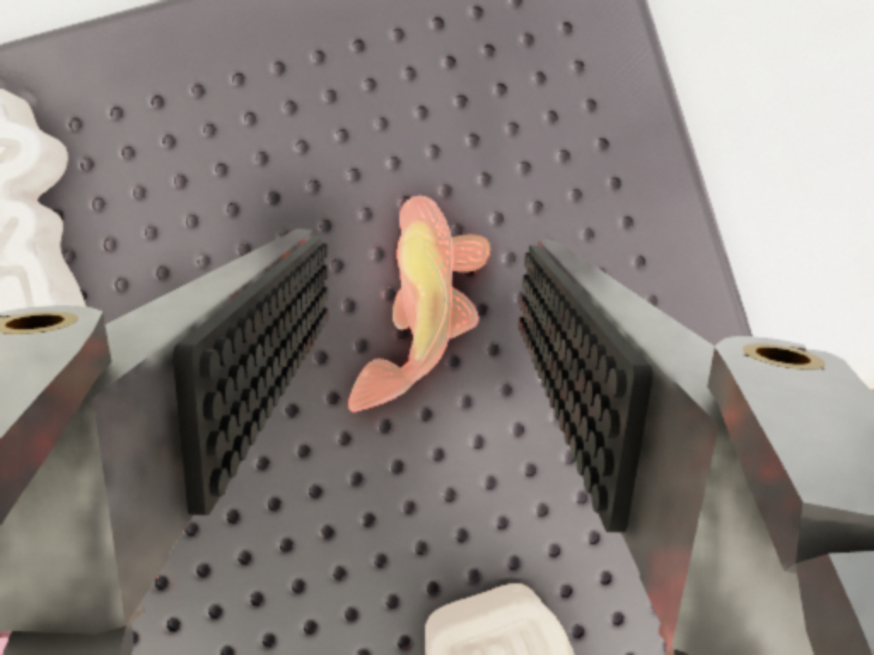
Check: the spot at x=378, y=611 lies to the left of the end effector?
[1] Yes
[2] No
1

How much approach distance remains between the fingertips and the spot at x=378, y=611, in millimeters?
17 mm.

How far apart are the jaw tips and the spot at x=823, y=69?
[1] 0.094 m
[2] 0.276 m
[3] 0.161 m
3

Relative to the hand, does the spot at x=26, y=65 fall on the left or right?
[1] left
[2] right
1

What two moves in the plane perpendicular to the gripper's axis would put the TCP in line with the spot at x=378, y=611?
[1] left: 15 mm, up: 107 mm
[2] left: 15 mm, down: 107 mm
2

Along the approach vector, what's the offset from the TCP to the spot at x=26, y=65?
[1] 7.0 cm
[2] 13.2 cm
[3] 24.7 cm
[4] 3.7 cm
1

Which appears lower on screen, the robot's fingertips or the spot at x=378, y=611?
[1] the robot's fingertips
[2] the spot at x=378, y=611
2

